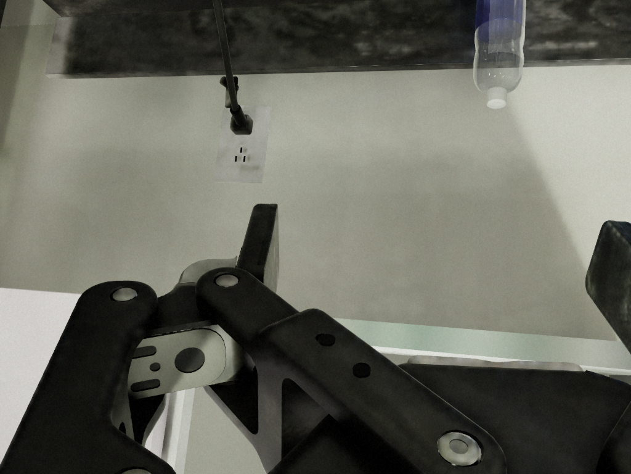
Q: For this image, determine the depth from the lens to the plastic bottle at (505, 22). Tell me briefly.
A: I'd say 0.674 m.
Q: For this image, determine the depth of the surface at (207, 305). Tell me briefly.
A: I'd say 0.109 m.
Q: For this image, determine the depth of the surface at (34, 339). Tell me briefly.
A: I'd say 0.473 m.
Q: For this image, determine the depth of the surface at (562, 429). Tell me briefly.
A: I'd say 0.086 m.
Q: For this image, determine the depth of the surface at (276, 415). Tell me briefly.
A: I'd say 0.099 m.
